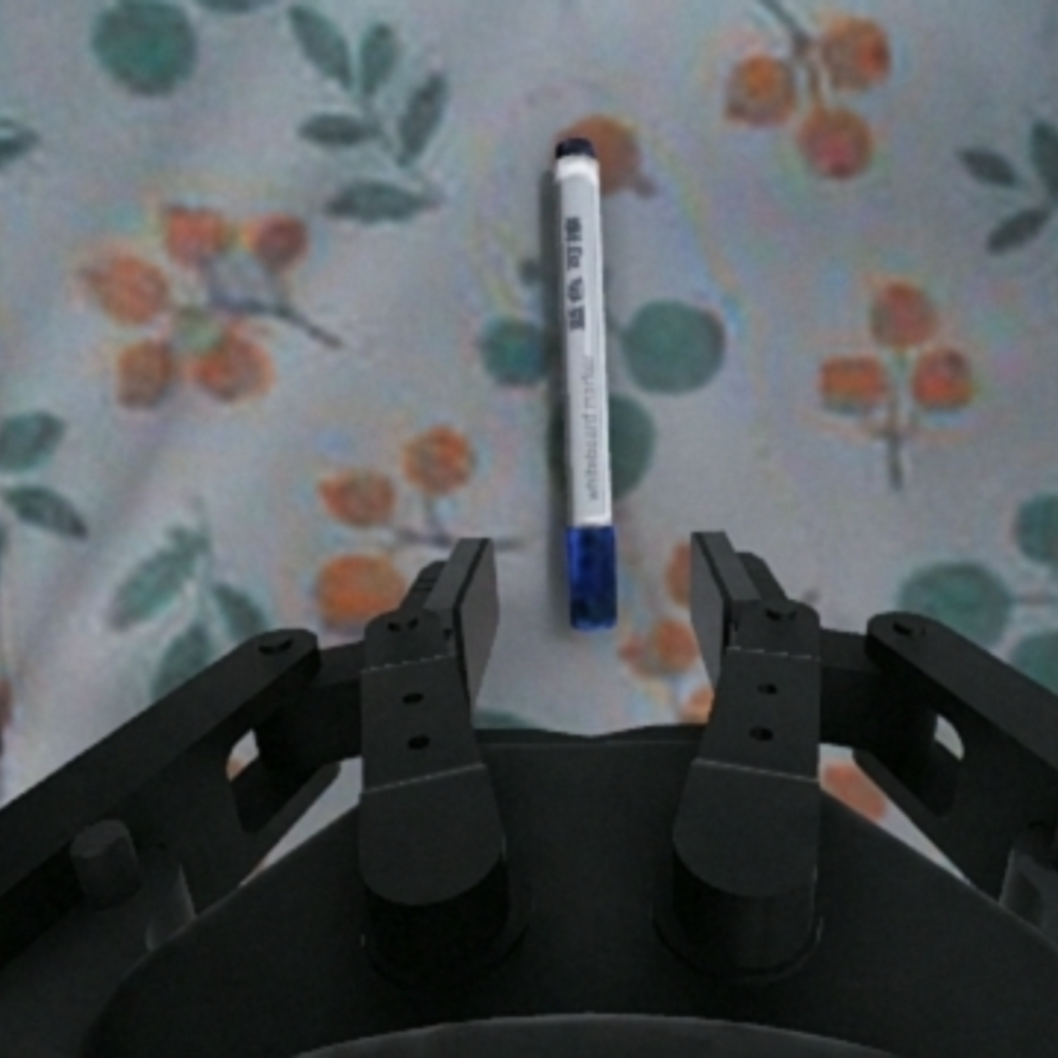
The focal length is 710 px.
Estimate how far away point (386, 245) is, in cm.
22.8
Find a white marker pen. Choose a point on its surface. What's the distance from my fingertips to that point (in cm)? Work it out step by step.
Where the fingertips would meet: pixel (592, 584), depth ≈ 15.5 cm
White marker pen: pixel (574, 189), depth ≈ 21.1 cm
Forward = object depth - fingertip depth = 21.1 - 15.5 = 5.6 cm
Right of the fingertips ≈ -0.5 cm
Down from the fingertips ≈ -11.3 cm
Straight-line distance = sqrt(forward^2 + right^2 + down^2) = sqrt(5.6^2 + (-0.5)^2 + (-11.3)^2) = 12.6 cm
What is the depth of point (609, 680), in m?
0.24
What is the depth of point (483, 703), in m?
0.24
